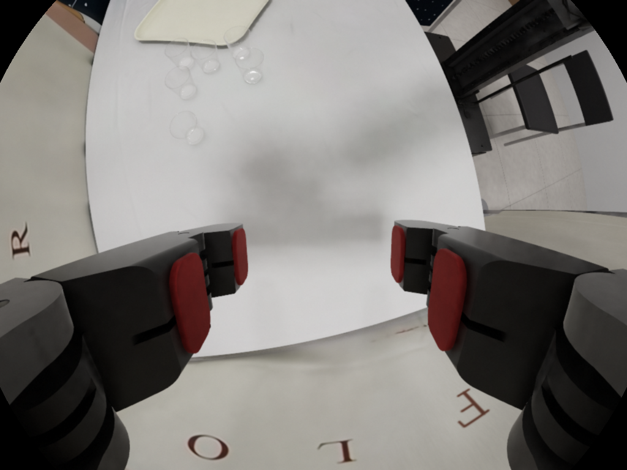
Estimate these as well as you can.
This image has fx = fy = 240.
[request] Find the depth of point (477, 68). [cm] Round it.
[reply] 49
[request] Find the depth of the clear shot glass seen at (185, 128). [cm] Round it.
[reply] 24
[request] Find the depth of point (481, 128). [cm] Round it.
[reply] 67
[request] Find the depth of point (477, 60). [cm] Round it.
[reply] 45
[request] Find the depth of point (401, 402). [cm] Round it.
[reply] 20
[request] Find the depth of point (407, 284). [cm] Round it.
[reply] 13
